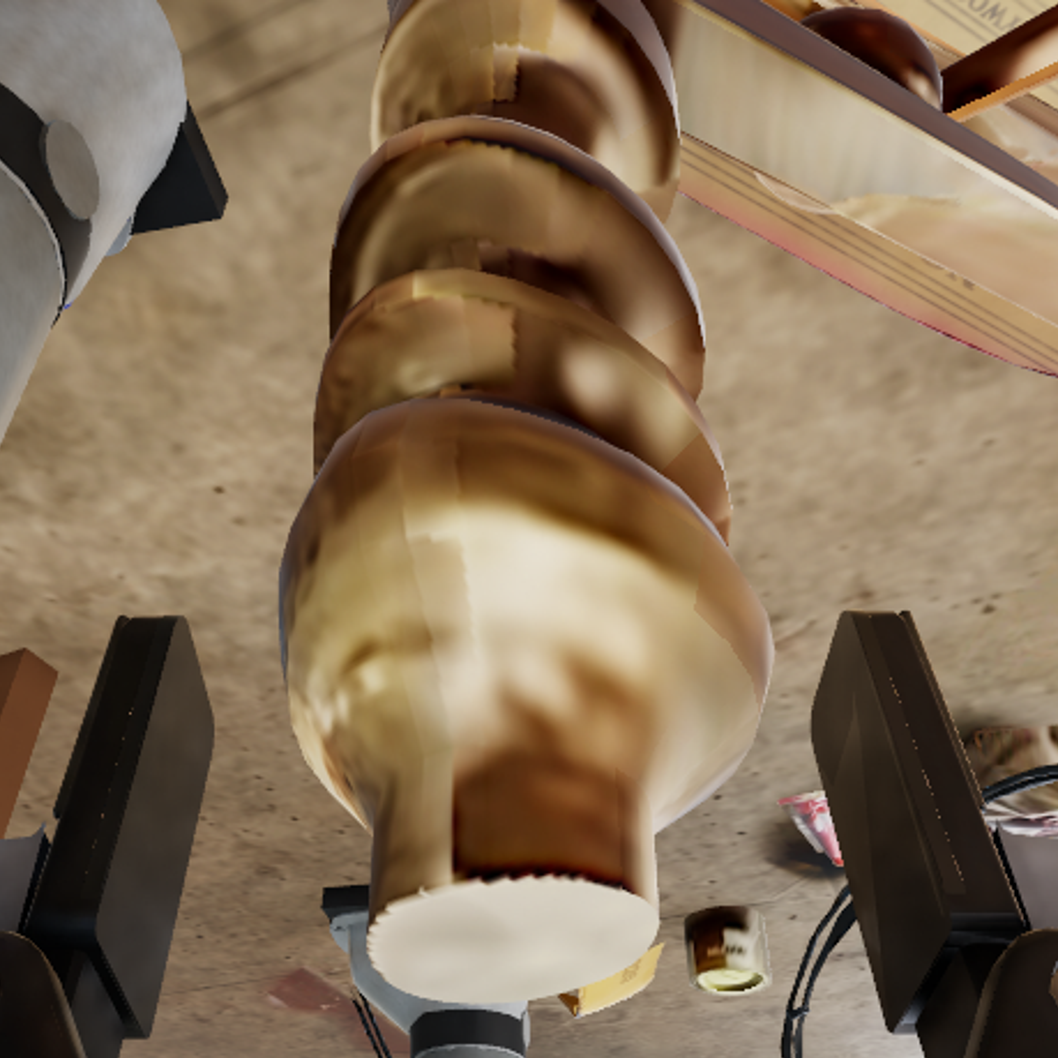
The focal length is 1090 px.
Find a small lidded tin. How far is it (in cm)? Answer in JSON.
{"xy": [713, 934], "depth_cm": 114.1}
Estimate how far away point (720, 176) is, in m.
0.504
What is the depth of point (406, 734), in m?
0.098
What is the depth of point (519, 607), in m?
0.095
